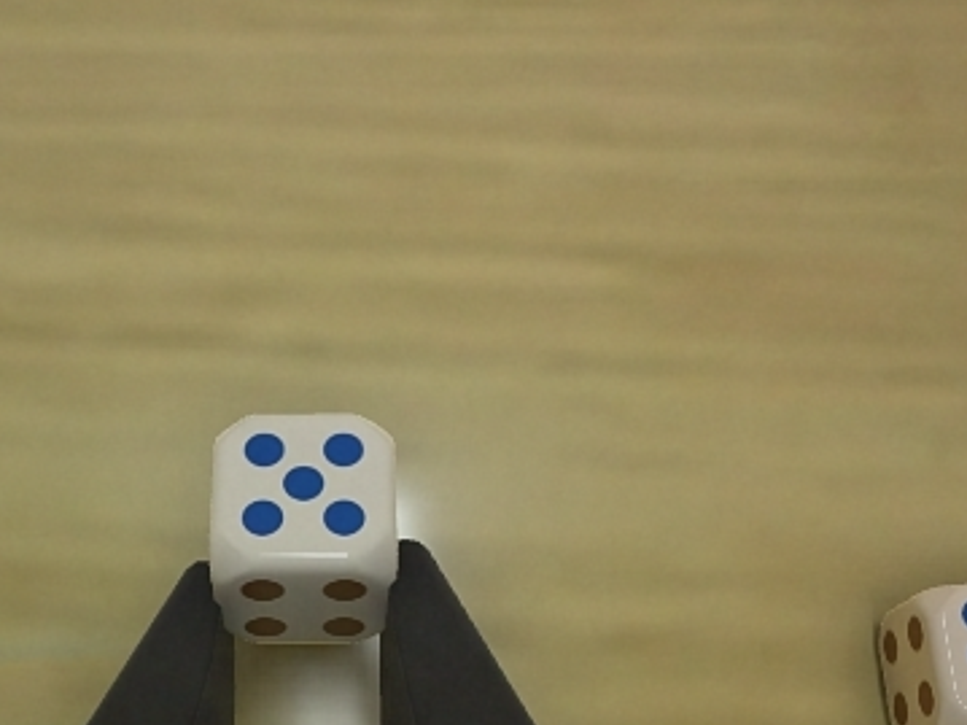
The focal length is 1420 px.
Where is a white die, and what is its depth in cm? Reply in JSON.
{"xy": [311, 553], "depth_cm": 10.2}
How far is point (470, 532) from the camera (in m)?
0.145
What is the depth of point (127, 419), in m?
0.149
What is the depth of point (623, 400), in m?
0.150
